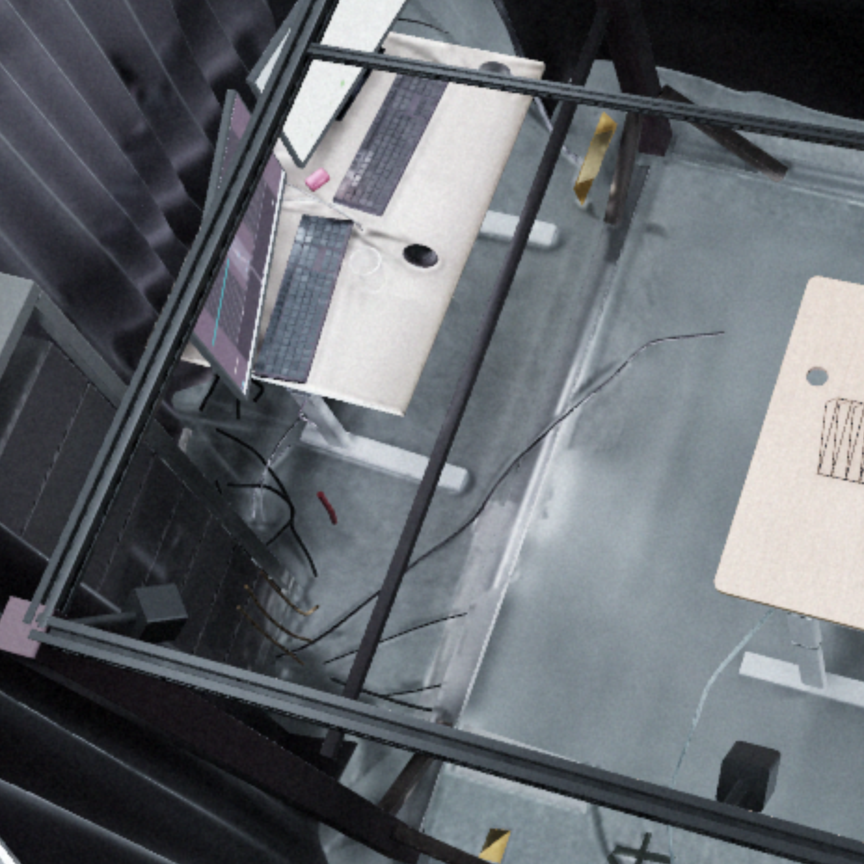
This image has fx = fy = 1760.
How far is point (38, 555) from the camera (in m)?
3.053
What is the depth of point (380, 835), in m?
4.076
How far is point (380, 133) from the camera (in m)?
4.359
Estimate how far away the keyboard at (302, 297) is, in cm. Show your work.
Real size ≈ 13.0 cm
Opposite edges: (278, 290), (329, 306)
Size in the image = √((329 − 278)² + (306 − 290)²) = 53 px
Distance = focal length × real size / size in the image = 1760 × 13.0 / 53 = 431.7 cm
